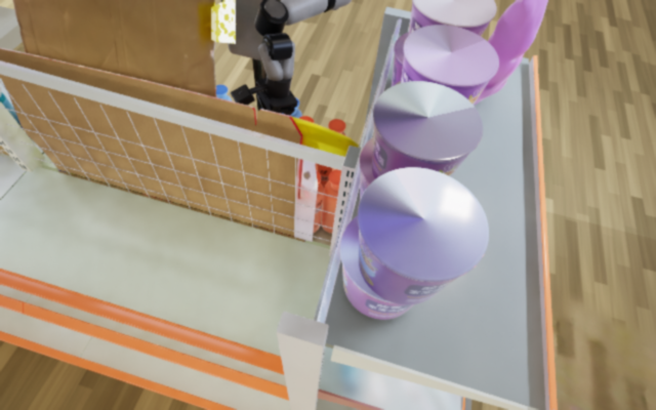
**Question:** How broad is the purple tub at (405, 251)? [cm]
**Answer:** 13.4 centimeters or so.

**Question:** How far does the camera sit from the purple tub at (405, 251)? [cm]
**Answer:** Roughly 40.1 centimeters.

